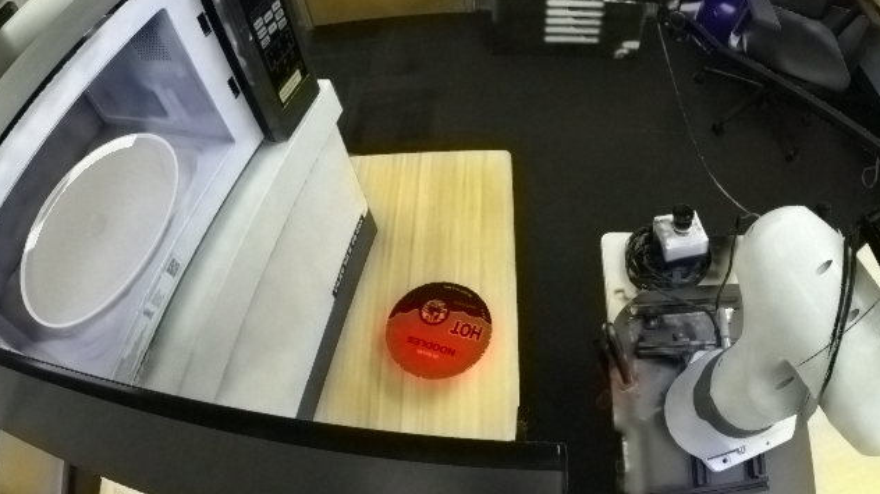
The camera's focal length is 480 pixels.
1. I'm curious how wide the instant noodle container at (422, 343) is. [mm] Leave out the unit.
144
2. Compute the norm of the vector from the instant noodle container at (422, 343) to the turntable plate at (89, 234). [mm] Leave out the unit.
436
